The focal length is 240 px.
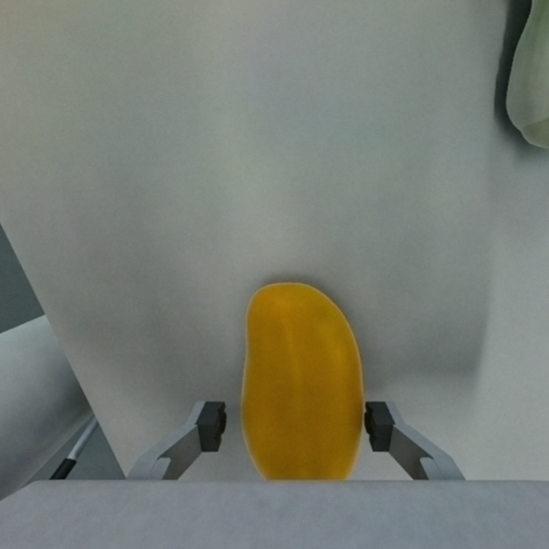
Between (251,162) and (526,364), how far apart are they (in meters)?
0.194

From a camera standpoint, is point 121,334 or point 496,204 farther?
point 121,334

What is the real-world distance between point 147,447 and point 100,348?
0.079 meters

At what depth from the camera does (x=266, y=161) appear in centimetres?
11.7

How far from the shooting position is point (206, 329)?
14.2 centimetres

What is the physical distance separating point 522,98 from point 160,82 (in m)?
0.144

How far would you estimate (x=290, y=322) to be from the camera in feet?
0.325

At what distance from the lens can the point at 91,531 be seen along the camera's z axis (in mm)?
71

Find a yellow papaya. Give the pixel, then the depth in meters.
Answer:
(297, 395), 0.101 meters

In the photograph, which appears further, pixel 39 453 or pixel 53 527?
pixel 39 453

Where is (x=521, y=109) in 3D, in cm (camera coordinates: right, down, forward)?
(9.5, -6.2, 8.7)

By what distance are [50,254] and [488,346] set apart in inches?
9.76

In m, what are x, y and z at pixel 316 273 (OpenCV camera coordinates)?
(0.024, 0.001, 0.128)

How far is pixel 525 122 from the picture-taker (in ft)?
0.286

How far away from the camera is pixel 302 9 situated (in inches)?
4.00

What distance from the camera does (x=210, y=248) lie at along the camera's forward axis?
13.0 cm

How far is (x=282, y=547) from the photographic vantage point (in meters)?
0.063

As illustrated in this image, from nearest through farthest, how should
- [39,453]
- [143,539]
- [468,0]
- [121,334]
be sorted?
[143,539] → [468,0] → [121,334] → [39,453]
